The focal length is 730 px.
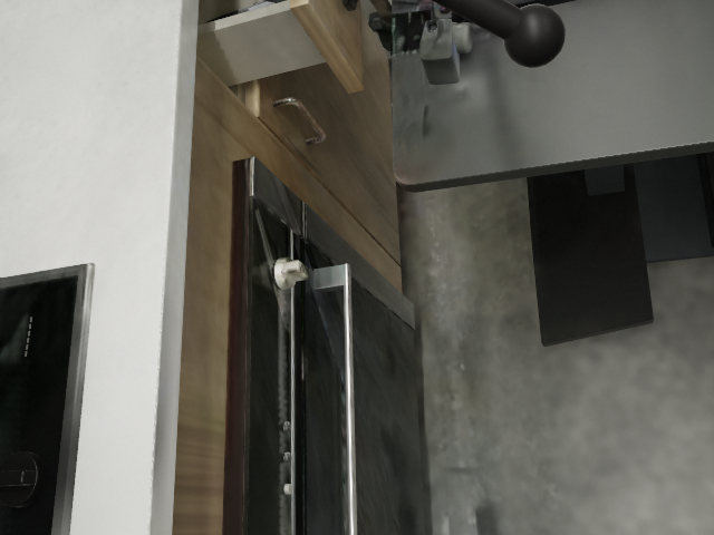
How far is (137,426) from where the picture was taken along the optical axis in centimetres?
54.2

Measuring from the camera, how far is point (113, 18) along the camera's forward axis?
68.8 cm

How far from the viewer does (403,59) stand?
720 millimetres

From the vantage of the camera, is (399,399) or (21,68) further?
(399,399)

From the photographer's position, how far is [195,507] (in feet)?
1.996

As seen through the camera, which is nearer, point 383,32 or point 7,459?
point 7,459

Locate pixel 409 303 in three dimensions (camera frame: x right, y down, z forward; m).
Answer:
(0.091, 0.062, 1.257)

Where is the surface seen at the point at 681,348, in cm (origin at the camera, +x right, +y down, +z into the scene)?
(55.0, 13.7, 124.2)

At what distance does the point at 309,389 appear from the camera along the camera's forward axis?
807 millimetres

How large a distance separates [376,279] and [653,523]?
1.974ft

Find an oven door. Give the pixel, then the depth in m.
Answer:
(357, 338), 0.983 m

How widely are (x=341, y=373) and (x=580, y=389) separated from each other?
55.7 centimetres

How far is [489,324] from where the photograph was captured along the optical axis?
136.9cm

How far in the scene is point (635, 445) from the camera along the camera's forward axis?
1.220 meters

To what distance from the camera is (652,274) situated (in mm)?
1295

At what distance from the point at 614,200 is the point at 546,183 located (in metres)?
0.121

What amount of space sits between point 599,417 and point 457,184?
743 millimetres

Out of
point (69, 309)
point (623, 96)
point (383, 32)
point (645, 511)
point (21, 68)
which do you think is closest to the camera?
point (69, 309)
